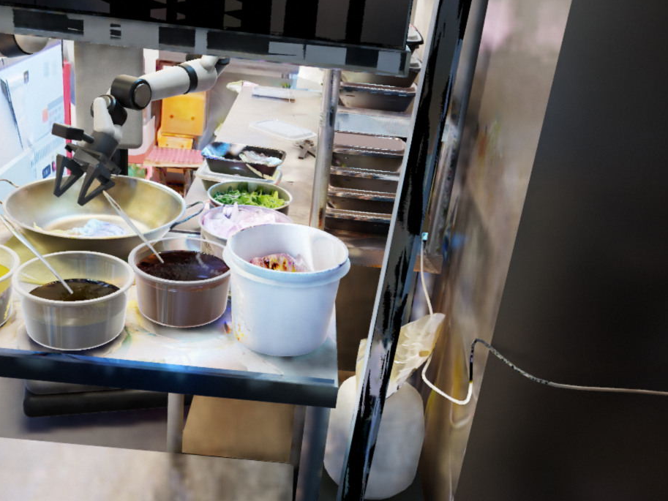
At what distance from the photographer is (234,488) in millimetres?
1683

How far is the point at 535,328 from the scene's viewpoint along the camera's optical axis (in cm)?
122.0

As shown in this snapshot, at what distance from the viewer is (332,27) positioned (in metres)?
0.936

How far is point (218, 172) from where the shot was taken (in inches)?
70.24

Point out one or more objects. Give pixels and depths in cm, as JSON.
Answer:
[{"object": "food box", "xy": [373, 100], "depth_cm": 152.4}, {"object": "black rectangular container", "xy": [216, 162], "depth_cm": 176.5}]

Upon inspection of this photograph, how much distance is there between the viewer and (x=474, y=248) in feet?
4.622

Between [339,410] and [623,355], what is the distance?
0.540 m

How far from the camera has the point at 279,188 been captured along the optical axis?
160.2 centimetres

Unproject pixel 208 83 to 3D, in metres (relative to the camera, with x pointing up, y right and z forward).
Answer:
(0.370, -0.278, 1.652)

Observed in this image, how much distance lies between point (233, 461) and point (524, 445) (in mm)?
747

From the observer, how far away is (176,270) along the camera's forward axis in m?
1.251

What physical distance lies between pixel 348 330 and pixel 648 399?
82.6 centimetres

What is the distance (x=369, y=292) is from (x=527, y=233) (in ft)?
3.369

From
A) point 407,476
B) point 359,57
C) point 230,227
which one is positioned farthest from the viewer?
point 407,476

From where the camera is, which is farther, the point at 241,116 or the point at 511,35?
the point at 241,116

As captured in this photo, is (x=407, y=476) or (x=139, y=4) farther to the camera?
(x=407, y=476)

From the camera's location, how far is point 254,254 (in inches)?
49.66

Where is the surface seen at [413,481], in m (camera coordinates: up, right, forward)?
(-0.487, 0.168, 1.570)
